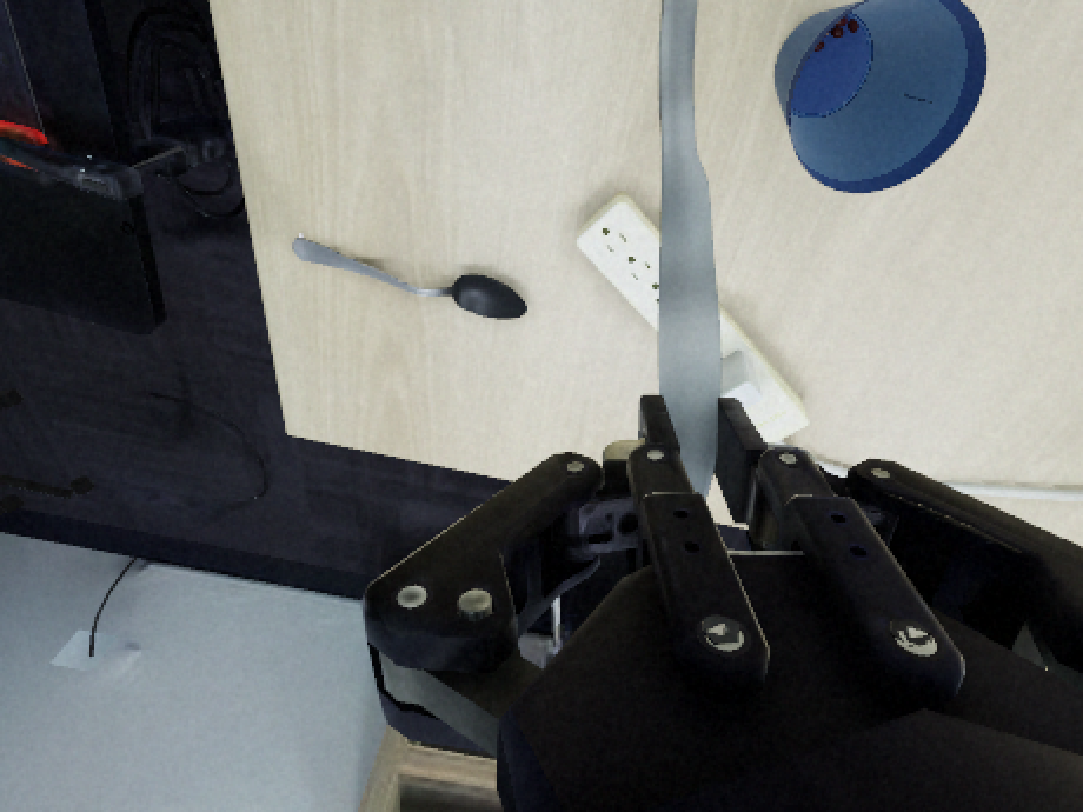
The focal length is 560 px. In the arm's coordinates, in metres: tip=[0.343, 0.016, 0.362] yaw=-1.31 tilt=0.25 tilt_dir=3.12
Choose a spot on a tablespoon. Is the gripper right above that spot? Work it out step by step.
Tablespoon: at (493, 295)
Where the gripper would land: (662, 165)
Gap right in the image ≈ -0.131 m
Gap up in the image ≈ -0.108 m
Image right, in the arm's axes = (cos(yaw), sin(yaw)) = (cos(-1.31), sin(-1.31)) = (0.258, -0.966)
Image up, in the arm's axes = (-sin(yaw), cos(yaw)) = (0.966, 0.258)
Move = gap right · image right + gap up · image up = -0.131 · (0.258, -0.966) + (-0.108) · (0.966, 0.258) = (-0.138, 0.099) m
Target = tip + move = (0.343, 0.016) + (-0.138, 0.099) = (0.205, 0.115) m
Length of the move = √((-0.138)² + 0.099²) = 0.170 m
Lined up (within 0.02 m)? 0.170 ≥ 0.02, so no
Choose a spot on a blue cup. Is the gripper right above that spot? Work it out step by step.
Blue cup: at (832, 109)
Where the gripper would land: (662, 165)
Gap right in the image ≈ 0.108 m
Gap up in the image ≈ 0.039 m
Image right, in the arm's axes = (cos(yaw), sin(yaw)) = (cos(-1.31), sin(-1.31)) = (0.258, -0.966)
Image up, in the arm's axes = (-sin(yaw), cos(yaw)) = (0.966, 0.258)
Move = gap right · image right + gap up · image up = 0.108 · (0.258, -0.966) + 0.039 · (0.966, 0.258) = (0.066, -0.094) m
Target = tip + move = (0.343, 0.016) + (0.066, -0.094) = (0.409, -0.078) m
Length of the move = √(0.066² + (-0.094)²) = 0.115 m
Lined up (within 0.02 m)? 0.115 ≥ 0.02, so no
